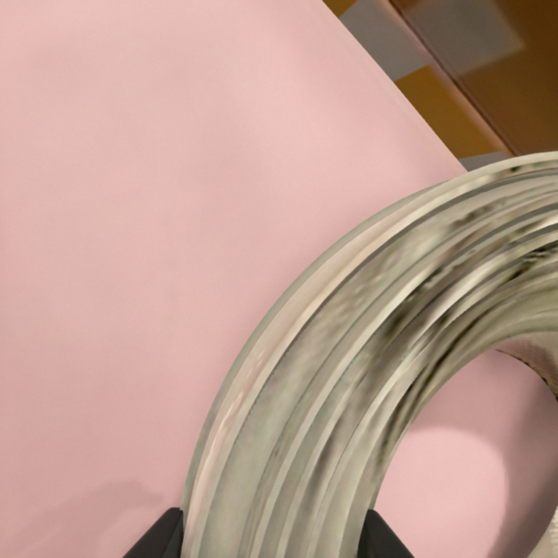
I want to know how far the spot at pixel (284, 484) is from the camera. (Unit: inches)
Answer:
3
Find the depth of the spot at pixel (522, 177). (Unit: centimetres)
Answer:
10
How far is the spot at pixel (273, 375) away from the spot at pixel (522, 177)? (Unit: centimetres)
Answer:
6
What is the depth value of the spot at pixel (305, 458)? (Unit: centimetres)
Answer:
8
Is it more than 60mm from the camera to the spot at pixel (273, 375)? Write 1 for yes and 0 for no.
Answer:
1
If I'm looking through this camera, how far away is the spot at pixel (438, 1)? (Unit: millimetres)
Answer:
208
